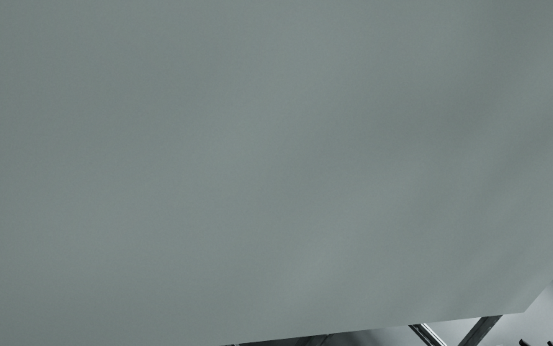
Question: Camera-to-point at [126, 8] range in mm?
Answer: 468mm

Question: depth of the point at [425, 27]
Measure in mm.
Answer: 715mm

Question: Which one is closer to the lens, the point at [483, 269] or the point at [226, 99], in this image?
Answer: the point at [226, 99]

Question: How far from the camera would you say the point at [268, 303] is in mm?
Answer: 893mm

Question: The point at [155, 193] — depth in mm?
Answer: 611mm

